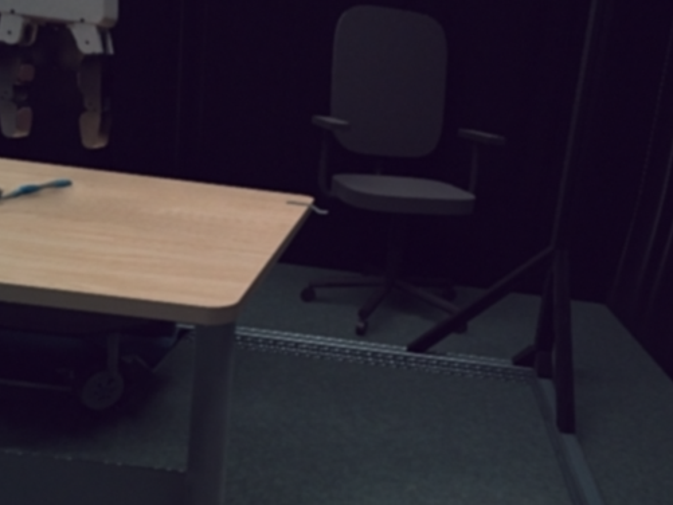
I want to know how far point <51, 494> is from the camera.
84 cm
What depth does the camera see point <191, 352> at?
204 cm
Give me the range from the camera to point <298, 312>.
245 cm
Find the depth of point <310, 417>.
171 cm
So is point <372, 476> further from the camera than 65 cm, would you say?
yes
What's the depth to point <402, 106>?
259 cm
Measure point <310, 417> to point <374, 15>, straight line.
156 cm
